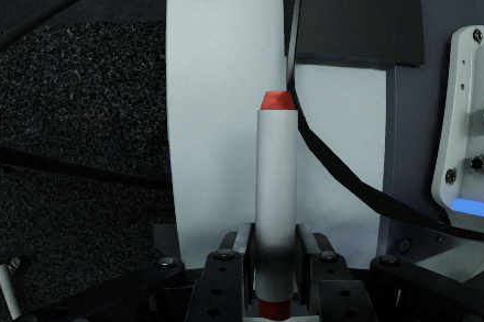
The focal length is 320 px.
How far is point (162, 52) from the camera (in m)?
0.840
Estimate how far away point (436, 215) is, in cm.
27.7
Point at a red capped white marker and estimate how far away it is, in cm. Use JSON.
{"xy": [277, 274], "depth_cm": 13.3}
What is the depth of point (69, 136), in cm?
78.9
